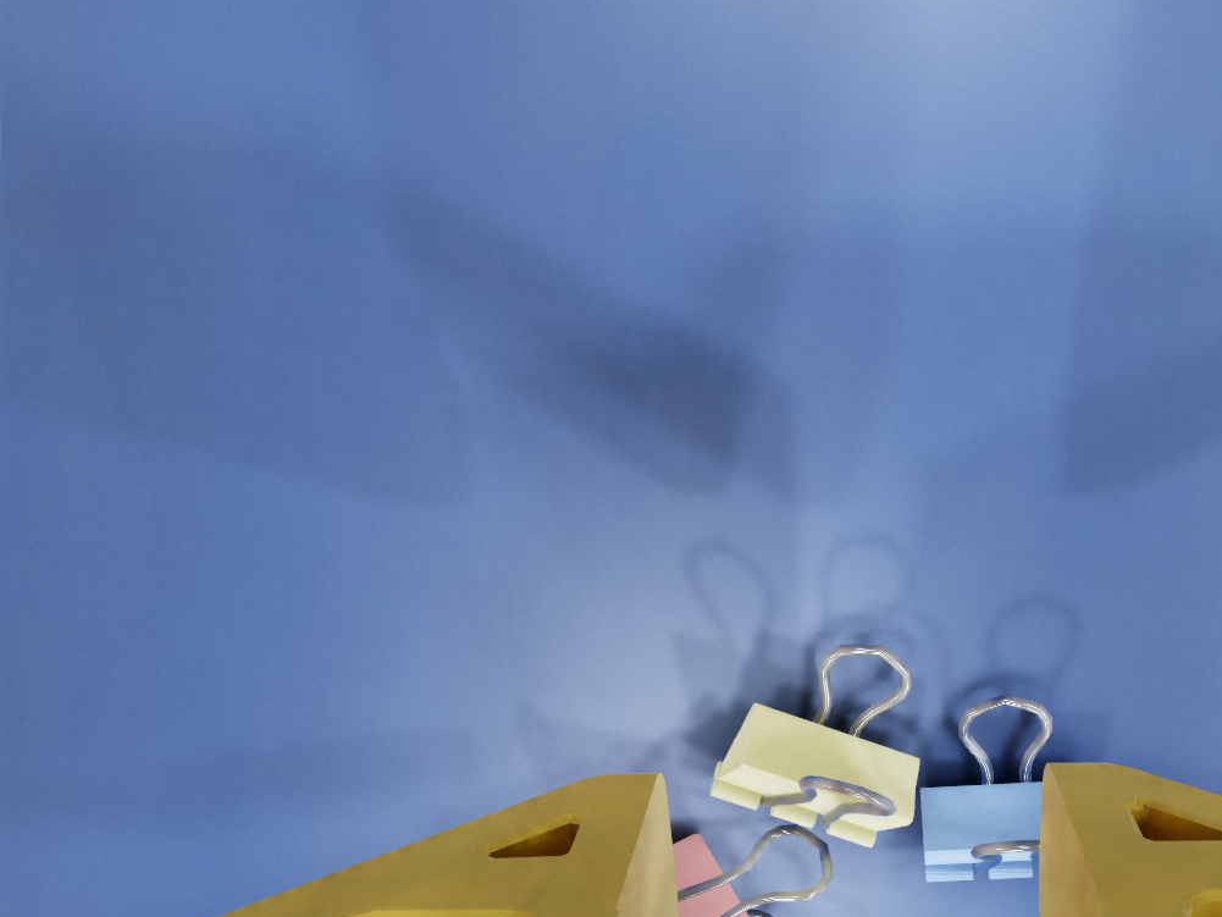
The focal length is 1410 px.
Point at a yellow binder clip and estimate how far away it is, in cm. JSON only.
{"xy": [809, 779], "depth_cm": 10.4}
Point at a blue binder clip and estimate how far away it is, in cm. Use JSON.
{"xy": [950, 827], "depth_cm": 11.5}
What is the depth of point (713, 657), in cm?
11.4
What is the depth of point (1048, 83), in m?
0.090
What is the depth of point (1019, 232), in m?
0.095
